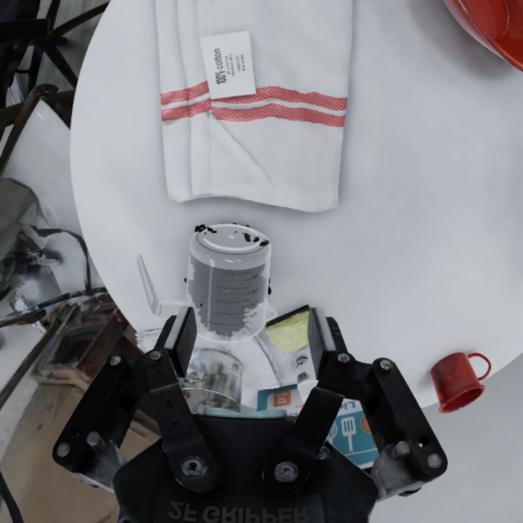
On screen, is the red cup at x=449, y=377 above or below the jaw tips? below
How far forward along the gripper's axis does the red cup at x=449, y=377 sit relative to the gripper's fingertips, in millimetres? 82 millimetres
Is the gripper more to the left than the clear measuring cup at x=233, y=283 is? no
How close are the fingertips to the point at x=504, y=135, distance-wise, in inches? 11.9 inches
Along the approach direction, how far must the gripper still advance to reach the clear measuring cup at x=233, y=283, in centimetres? 4.5 centimetres
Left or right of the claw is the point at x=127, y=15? left
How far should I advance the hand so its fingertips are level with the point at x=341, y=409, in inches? 2.8 inches
